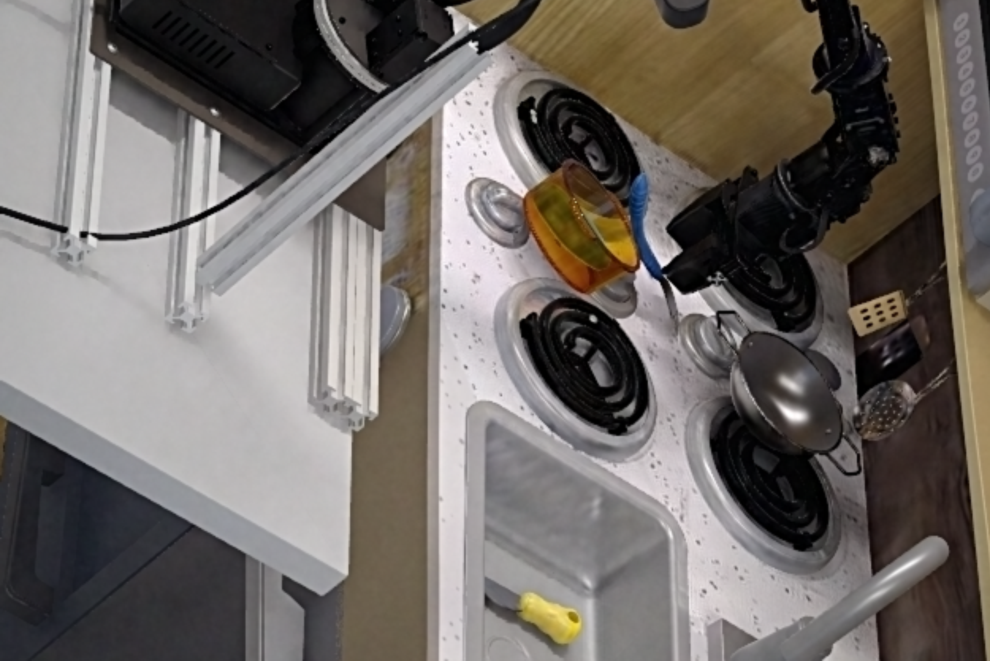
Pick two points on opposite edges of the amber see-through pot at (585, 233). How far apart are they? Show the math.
Physical size ≈ 8.1 cm
Edge pixels: (548, 177), (616, 280)
Size in pixels = √((616 − 548)² + (280 − 177)²) = 123 px
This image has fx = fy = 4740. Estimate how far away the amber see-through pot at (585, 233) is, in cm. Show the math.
Depth = focal length × physical size ÷ size in pixels = 4740 × 8.1 ÷ 123 = 312.1 cm
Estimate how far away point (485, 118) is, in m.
3.194
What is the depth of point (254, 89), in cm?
293.8
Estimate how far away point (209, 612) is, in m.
3.082
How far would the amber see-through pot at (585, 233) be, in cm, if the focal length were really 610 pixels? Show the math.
Depth = focal length × physical size ÷ size in pixels = 610 × 8.1 ÷ 123 = 40.2 cm
